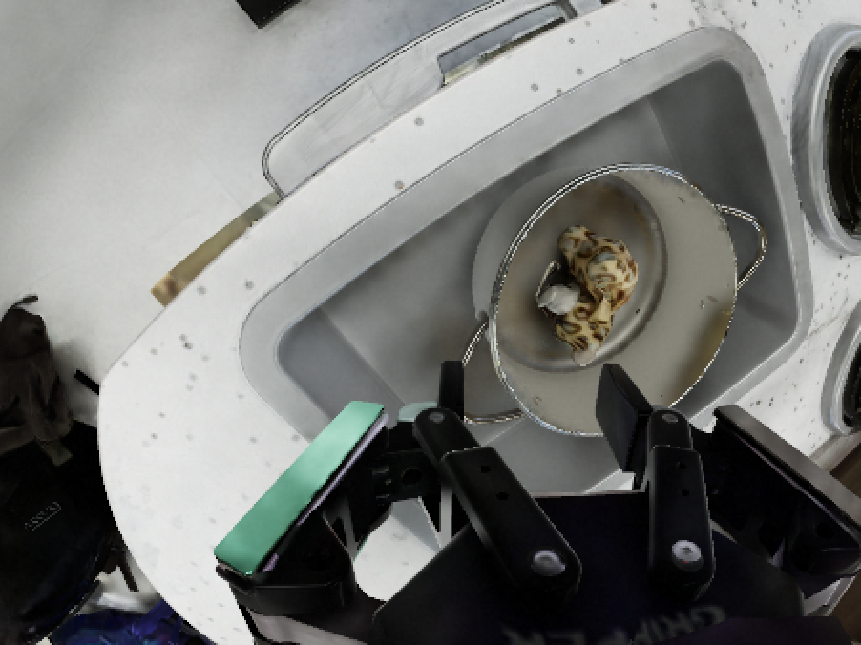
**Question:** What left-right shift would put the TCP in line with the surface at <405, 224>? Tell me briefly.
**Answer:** Roughly 44 millimetres to the left for the surface at <405, 224>.

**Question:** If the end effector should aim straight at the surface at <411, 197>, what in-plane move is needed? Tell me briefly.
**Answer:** 42 millimetres to the left and 64 millimetres up, roughly.

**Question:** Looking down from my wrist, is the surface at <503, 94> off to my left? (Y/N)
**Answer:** Y.

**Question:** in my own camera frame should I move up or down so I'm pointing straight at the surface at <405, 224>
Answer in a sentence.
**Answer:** Go up.

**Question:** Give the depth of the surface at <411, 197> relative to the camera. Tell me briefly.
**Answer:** 148 millimetres.

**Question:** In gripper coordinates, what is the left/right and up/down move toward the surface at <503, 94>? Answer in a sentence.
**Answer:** The alignment correction needed for the surface at <503, 94> in the gripper's own frame is 12 millimetres to the left and 100 millimetres up.

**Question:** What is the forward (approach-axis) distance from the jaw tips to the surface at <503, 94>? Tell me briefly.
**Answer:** 15 millimetres along the approach axis.

